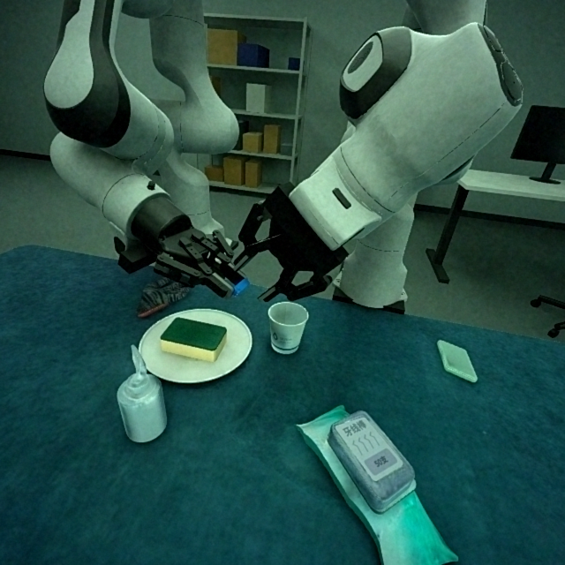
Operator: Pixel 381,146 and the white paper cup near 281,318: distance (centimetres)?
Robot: 41.9 centimetres.
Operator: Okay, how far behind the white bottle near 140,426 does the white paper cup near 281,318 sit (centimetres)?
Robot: 21.7 centimetres.
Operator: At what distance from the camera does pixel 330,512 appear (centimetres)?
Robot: 38.2 centimetres.
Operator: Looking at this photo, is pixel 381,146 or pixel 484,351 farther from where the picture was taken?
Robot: Pixel 484,351.
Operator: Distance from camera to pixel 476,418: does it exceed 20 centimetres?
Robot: Yes.
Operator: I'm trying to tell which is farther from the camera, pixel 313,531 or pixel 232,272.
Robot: Pixel 232,272.
